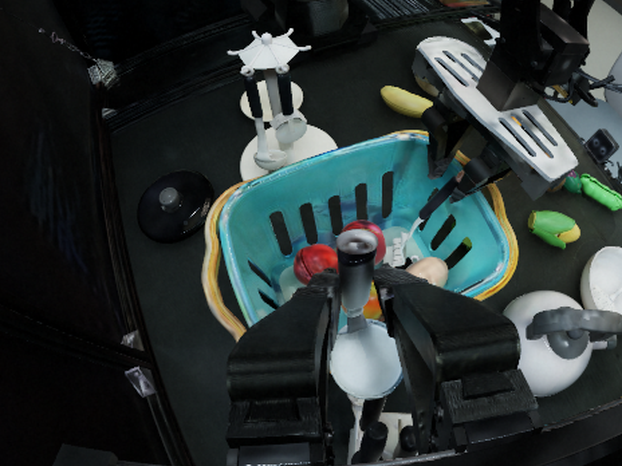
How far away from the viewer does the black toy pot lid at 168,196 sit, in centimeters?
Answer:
46.0 cm
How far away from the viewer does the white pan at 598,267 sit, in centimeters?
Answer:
40.3 cm
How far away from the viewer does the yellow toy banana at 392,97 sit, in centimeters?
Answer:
52.5 cm
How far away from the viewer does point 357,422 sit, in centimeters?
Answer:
26.2 cm
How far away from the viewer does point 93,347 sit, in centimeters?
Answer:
27.3 cm
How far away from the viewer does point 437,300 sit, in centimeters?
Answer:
9.9 cm
